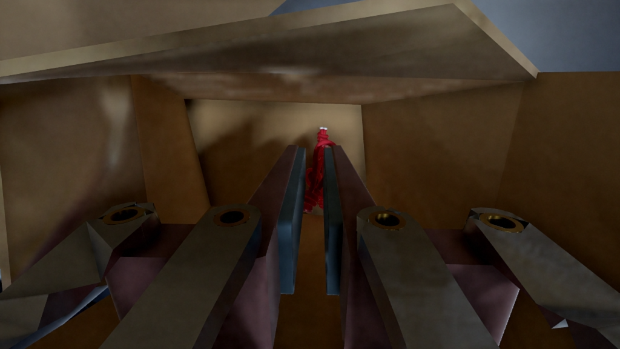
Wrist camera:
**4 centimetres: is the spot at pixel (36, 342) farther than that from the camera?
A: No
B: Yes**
B

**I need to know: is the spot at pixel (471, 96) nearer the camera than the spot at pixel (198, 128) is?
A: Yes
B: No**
A

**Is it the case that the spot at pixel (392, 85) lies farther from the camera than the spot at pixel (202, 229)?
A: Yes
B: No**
A

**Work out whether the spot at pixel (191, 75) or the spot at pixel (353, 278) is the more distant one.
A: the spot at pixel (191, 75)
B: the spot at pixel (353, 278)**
A

